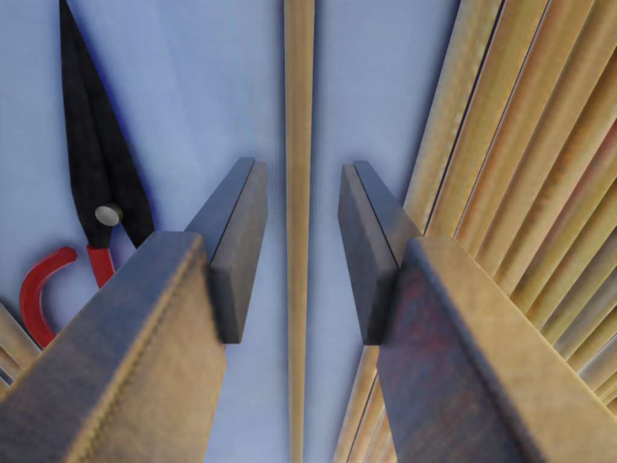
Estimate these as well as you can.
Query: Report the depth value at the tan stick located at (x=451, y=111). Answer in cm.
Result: About 8.7 centimeters
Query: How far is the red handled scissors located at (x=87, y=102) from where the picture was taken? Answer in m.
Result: About 0.089 meters
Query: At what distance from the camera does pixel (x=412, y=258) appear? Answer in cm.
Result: About 3.8 centimeters
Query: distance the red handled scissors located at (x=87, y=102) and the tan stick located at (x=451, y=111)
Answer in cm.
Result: About 10.8 centimeters
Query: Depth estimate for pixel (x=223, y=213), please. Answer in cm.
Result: About 5.6 centimeters
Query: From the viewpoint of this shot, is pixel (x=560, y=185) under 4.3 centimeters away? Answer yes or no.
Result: No
